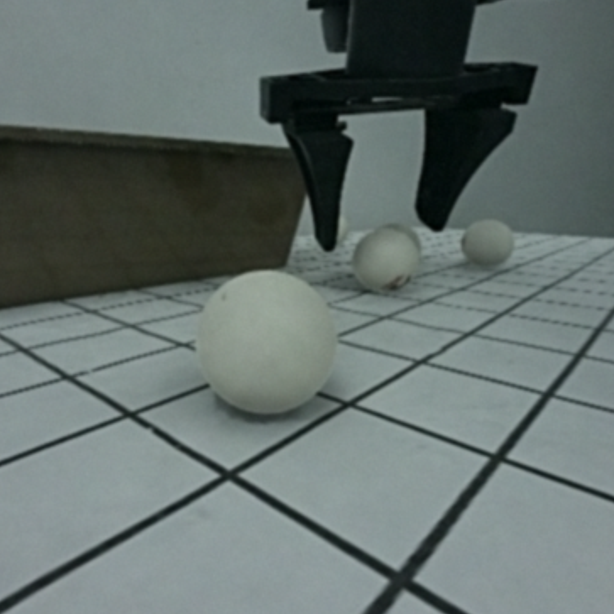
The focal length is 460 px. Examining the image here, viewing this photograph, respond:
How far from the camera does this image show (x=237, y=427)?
0.120 meters

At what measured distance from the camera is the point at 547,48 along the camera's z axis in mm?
1249

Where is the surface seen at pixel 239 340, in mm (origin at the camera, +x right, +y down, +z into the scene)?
(-19, 8, 110)

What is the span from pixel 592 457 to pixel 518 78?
8.20 inches

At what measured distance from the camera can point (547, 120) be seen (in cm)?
133.2

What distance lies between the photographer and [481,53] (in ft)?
3.263

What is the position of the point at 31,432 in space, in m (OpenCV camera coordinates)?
(-0.073, 0.032, 0.109)

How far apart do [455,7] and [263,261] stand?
0.673 ft

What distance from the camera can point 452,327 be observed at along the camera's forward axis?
0.223 metres

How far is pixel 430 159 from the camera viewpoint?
11.22 inches

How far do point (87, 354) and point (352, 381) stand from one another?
99mm

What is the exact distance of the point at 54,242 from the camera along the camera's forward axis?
22.9cm

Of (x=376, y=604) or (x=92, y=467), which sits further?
(x=92, y=467)

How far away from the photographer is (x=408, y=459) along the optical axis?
0.111 m
